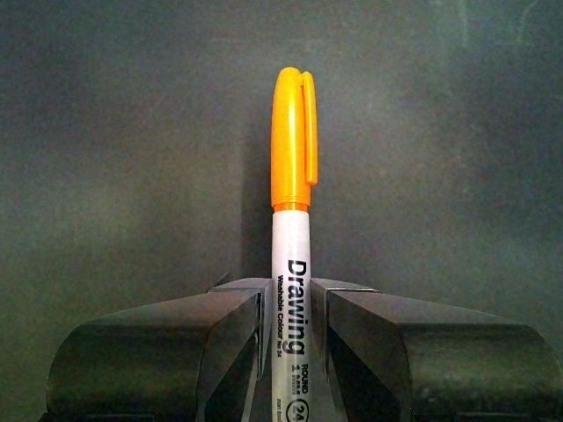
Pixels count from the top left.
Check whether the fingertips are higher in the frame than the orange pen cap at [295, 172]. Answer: No.
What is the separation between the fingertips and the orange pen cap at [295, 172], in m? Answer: Distance is 0.038 m.
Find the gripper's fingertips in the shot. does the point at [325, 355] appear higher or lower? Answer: In the shot, the point at [325, 355] appears lower than the gripper's fingertips.
